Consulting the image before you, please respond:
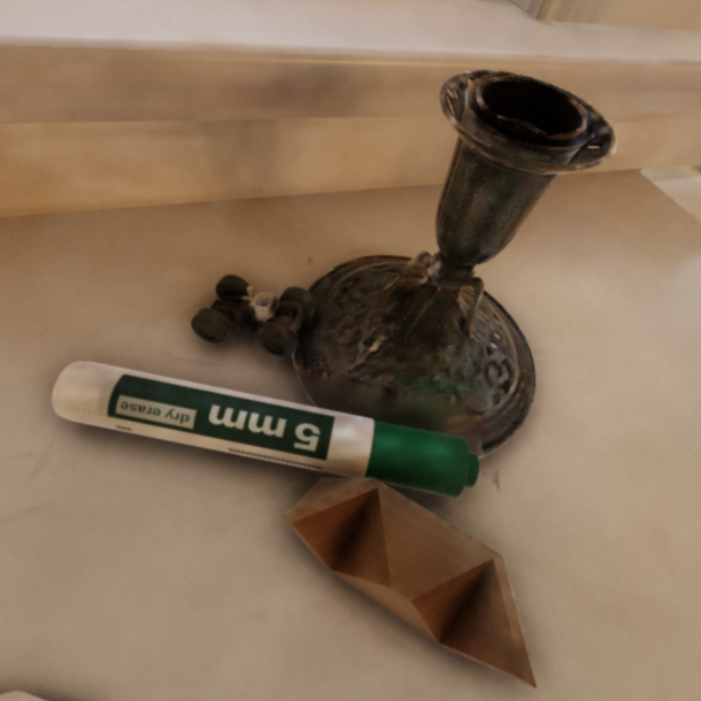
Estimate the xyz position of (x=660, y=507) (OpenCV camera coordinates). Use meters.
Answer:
(0.103, 0.052, 0.141)

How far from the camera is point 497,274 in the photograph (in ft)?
0.653

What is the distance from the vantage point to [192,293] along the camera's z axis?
16.4cm

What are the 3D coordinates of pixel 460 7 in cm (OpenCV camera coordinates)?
(4.9, -15.2, 18.7)

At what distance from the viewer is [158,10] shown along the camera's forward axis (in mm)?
134

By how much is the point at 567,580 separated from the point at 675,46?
0.808ft

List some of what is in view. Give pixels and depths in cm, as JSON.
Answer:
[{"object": "dark metal candle holder", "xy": [424, 353], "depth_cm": 13.7}, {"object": "marker pen", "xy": [332, 432], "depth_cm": 11.7}, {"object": "tiny black buggy", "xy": [286, 317], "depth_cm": 14.2}]

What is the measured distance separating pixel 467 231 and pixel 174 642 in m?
0.122

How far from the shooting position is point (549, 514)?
13.4cm

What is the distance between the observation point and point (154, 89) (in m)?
0.128

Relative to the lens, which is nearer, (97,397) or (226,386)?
(97,397)

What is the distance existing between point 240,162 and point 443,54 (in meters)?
0.092

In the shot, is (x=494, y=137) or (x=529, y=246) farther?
(x=529, y=246)

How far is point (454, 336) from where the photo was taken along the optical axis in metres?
0.139

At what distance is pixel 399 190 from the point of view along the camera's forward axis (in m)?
0.227

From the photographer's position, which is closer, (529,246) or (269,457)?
(269,457)

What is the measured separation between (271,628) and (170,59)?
15.9 centimetres

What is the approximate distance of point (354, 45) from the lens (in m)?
0.142
